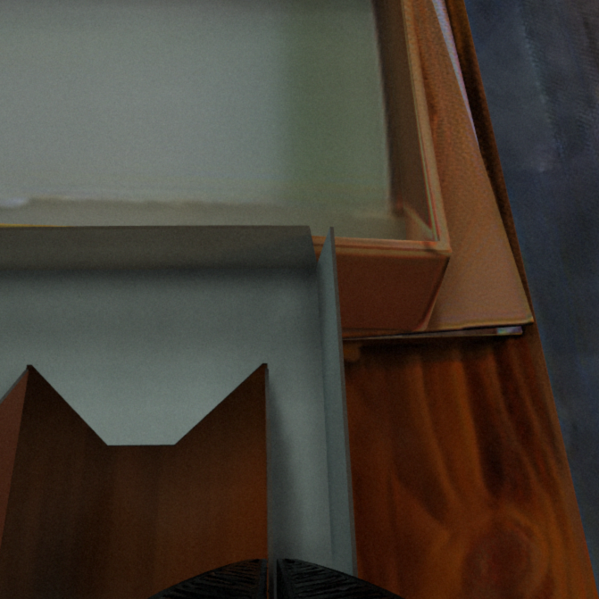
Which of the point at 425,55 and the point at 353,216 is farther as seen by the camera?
the point at 425,55

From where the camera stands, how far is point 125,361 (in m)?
0.254

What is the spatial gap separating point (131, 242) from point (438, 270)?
13.4 cm

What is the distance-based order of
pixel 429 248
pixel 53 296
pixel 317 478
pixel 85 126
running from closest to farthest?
1. pixel 317 478
2. pixel 53 296
3. pixel 429 248
4. pixel 85 126

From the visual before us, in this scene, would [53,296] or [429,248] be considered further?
[429,248]

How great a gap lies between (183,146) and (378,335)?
15.0cm

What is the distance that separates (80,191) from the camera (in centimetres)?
37.7

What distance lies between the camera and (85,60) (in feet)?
1.387

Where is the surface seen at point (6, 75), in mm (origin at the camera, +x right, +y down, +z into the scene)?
(-171, -131, 414)

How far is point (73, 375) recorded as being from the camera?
25.1cm

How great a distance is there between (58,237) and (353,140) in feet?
0.676

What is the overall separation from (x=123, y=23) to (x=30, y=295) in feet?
0.792

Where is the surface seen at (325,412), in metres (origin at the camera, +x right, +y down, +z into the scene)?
(0.009, 0.039, 0.246)

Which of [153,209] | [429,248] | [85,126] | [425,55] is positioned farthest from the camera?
[425,55]

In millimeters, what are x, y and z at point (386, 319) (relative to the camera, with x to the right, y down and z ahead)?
(41, 9, 343)

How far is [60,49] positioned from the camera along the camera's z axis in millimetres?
426

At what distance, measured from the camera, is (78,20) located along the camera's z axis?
43.9 cm

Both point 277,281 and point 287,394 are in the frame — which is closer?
point 287,394

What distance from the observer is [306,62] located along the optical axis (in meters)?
0.432

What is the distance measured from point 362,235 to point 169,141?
0.393 ft

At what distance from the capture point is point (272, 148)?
0.398 metres

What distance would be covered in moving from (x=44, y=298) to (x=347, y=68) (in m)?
0.248

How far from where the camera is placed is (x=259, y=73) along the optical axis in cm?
42.5
